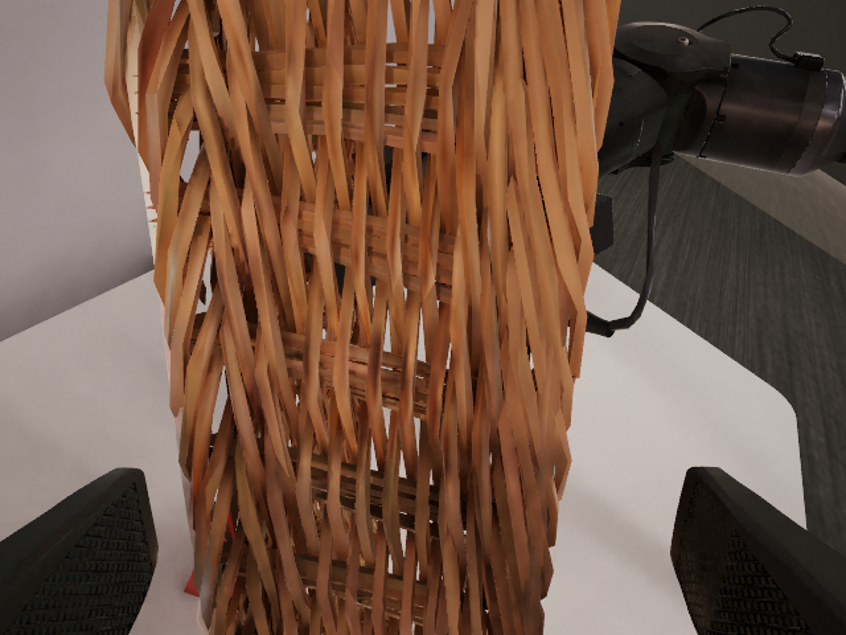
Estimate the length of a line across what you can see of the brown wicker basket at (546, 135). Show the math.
Real size ~ 6.9 cm
Opposite edges: (161, 317), (586, 317)
Size in pixels = 586 - 161 = 425 px
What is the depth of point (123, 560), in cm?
10.6
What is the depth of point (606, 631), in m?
0.477
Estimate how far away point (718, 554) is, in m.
0.100
